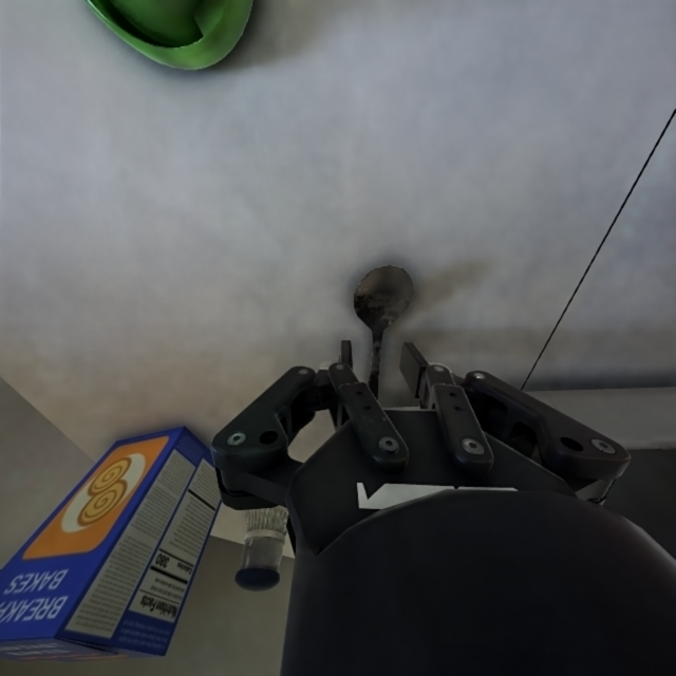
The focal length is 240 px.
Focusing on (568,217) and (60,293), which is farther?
(60,293)

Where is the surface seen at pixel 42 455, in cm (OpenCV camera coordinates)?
(-50.5, 20.1, 41.8)

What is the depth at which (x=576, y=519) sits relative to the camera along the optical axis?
1.35 inches

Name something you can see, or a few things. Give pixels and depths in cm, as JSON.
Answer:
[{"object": "blue food box", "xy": [96, 567], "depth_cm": 15.8}, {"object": "spoon", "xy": [385, 299], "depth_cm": 16.2}, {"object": "dish brush", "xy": [262, 546], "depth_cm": 32.3}]

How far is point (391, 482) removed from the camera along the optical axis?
0.067 m

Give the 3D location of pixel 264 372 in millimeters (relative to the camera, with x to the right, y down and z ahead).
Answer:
(-62, 29, 206)

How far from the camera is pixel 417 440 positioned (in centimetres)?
8.2

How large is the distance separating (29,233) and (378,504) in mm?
234

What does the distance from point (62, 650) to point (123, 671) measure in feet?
1.473

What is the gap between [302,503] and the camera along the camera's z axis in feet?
0.206

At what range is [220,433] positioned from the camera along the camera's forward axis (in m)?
0.081

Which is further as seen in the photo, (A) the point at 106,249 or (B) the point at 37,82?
(A) the point at 106,249

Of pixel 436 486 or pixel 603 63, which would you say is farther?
pixel 603 63

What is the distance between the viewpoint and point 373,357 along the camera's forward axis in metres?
0.185

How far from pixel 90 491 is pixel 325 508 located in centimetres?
27.4

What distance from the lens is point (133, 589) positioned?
0.569ft

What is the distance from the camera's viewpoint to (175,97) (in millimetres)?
111
